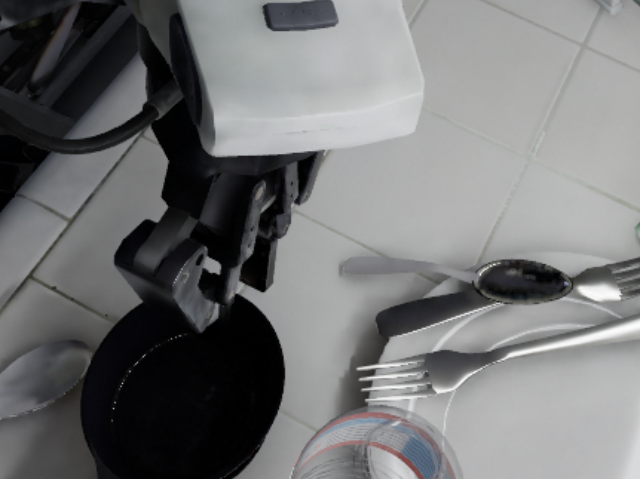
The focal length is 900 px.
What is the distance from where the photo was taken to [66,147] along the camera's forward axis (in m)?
0.26

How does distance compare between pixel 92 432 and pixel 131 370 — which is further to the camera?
pixel 131 370

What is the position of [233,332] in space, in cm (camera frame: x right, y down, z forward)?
(-4.3, 4.7, 45.4)

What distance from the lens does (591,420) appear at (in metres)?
0.48

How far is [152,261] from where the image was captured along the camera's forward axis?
1.086ft

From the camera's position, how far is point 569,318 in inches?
20.04

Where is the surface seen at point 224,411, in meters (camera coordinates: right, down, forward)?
(-0.046, 0.084, 0.439)

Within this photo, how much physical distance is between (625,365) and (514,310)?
7.0cm

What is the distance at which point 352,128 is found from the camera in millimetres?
248

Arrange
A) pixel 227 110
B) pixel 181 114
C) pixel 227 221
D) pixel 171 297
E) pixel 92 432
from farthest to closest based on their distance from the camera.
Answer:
1. pixel 92 432
2. pixel 227 221
3. pixel 171 297
4. pixel 181 114
5. pixel 227 110

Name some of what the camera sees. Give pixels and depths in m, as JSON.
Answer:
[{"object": "utensil", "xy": [413, 315], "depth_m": 0.482}, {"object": "spoon", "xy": [523, 288], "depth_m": 0.485}, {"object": "metal fork", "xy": [438, 368], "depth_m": 0.473}]

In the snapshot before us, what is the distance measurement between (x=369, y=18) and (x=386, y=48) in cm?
1.1

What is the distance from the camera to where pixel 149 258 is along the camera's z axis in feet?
1.09

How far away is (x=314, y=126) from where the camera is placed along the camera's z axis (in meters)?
0.24

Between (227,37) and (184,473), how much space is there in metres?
0.25

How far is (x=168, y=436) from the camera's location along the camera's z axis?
1.411 ft

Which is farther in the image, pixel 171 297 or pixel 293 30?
pixel 171 297

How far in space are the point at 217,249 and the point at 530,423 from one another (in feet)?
0.69
